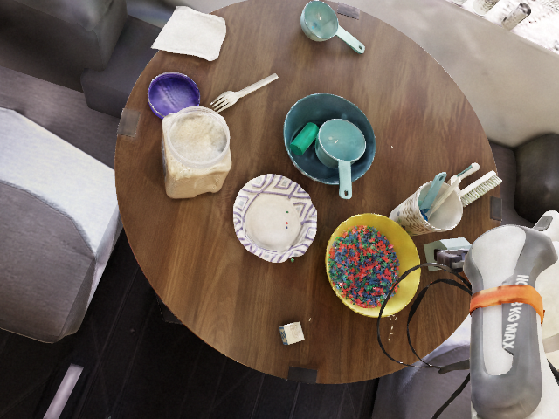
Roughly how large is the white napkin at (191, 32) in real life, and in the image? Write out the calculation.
Real size ≈ 11.5 cm
Opposite edges: (164, 26), (223, 39)
Size in pixels = √((223 - 164)² + (39 - 26)²) = 60 px
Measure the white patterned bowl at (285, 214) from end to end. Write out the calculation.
Real size ≈ 15.1 cm
Opposite edges: (236, 197), (313, 239)
Size in pixels = √((313 - 236)² + (239 - 197)²) = 88 px
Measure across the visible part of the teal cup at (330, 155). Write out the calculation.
Real size ≈ 7.4 cm
Opposite edges: (315, 151), (354, 162)
Size in pixels = √((354 - 315)² + (162 - 151)²) = 41 px
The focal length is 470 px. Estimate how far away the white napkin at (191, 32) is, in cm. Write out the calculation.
Depth = focal length × real size / size in pixels = 470 × 11.5 / 60 = 90.1 cm
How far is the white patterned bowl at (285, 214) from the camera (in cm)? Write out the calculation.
Depth = focal length × real size / size in pixels = 470 × 15.1 / 88 = 80.6 cm
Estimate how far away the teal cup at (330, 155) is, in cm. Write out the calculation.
Depth = focal length × real size / size in pixels = 470 × 7.4 / 41 = 84.8 cm
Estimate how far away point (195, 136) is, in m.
0.71
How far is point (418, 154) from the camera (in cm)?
95.6
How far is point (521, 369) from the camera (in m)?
0.40
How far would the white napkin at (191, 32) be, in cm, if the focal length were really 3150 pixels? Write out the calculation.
Depth = focal length × real size / size in pixels = 3150 × 11.5 / 60 = 603.8 cm
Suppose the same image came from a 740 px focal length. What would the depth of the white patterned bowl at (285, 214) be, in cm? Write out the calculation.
Depth = focal length × real size / size in pixels = 740 × 15.1 / 88 = 127.0 cm
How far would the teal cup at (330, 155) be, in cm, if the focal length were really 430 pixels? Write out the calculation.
Depth = focal length × real size / size in pixels = 430 × 7.4 / 41 = 77.6 cm
